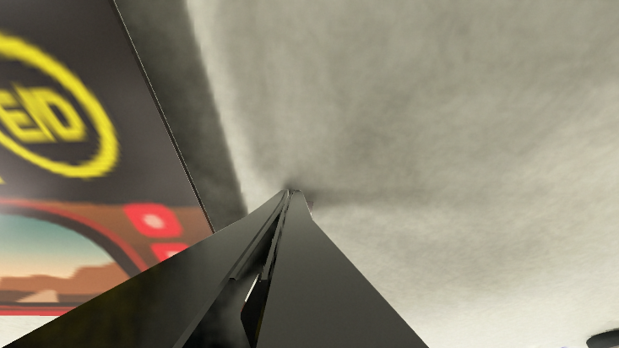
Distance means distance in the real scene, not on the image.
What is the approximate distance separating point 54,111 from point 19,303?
0.142 m

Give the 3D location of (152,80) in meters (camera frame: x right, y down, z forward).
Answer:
(-0.051, -0.030, 0.071)

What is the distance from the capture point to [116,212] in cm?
7.8

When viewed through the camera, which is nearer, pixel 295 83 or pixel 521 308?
pixel 295 83

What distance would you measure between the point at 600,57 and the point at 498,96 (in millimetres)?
27

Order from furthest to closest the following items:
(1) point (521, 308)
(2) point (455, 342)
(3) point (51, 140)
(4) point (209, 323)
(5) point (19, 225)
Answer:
1. (2) point (455, 342)
2. (1) point (521, 308)
3. (5) point (19, 225)
4. (3) point (51, 140)
5. (4) point (209, 323)

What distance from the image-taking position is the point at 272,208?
0.223ft

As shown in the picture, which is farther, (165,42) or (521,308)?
(521,308)

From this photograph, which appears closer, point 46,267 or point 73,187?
point 73,187

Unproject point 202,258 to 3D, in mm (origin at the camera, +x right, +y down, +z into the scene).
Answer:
(-20, 16, 39)

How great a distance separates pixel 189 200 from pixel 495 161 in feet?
0.377

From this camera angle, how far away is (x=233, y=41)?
64 millimetres

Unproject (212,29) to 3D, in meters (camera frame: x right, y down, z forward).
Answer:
(-0.028, -0.041, 0.063)

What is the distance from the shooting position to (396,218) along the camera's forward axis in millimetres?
100

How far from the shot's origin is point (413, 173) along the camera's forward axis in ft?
0.283

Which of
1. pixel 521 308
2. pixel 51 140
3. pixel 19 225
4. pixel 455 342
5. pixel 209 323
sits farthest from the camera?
pixel 455 342

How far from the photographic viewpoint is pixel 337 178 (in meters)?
0.089

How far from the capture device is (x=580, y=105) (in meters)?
0.069

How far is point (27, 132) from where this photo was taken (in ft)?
0.204

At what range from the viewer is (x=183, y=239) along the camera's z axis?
0.085 metres

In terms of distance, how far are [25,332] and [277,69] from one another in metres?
0.318

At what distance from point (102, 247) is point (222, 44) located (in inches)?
3.76

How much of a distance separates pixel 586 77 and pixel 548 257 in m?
0.098
